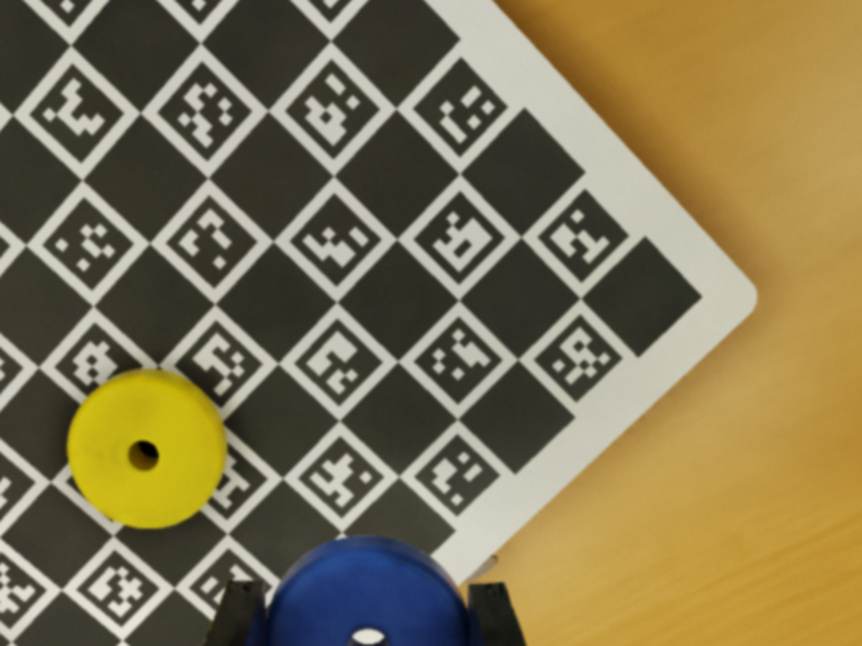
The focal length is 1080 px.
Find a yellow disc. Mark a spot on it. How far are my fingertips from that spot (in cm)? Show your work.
Where the fingertips would meet: at (368, 628), depth ≈ 20.7 cm
Yellow disc: at (116, 451), depth ≈ 25.3 cm
Forward = object depth - fingertip depth = 25.3 - 20.7 = 4.6 cm
Right of the fingertips ≈ -5.9 cm
Down from the fingertips ≈ -3.5 cm
Distance = √(forward² + right² + down²) = √(4.6² + (-5.9)² + (-3.5)²) = 8.3 cm
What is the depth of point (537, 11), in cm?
25.2
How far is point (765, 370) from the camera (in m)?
0.284
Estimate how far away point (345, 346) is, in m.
0.256
